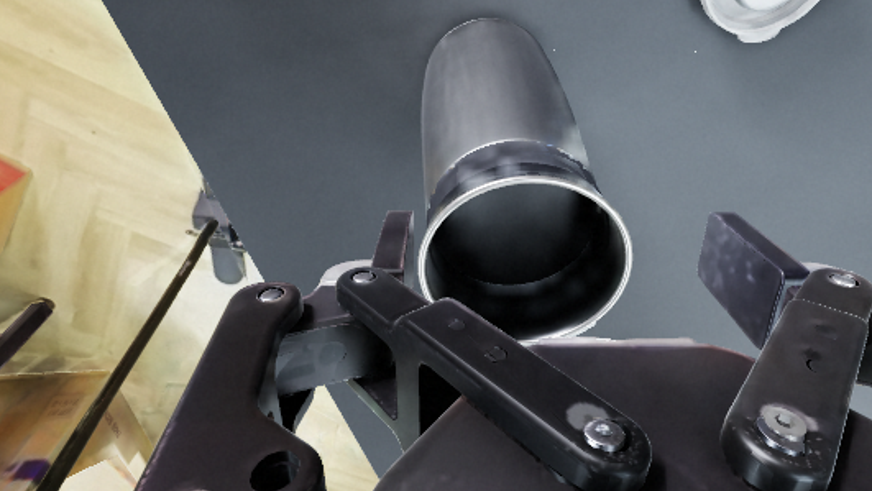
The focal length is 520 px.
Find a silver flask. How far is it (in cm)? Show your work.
Position in the image: (559, 278)
Edge pixels: (423, 180), (597, 184)
Size in pixels = √((597 − 423)² + (184 − 180)²) = 174 px
Real size ≈ 7.8 cm
Distance from the camera = focal length × real size ÷ size in pixels = 520 × 7.8 ÷ 174 = 23.3 cm
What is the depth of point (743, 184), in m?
0.444
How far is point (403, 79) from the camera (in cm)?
39.8
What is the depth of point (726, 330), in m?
0.536
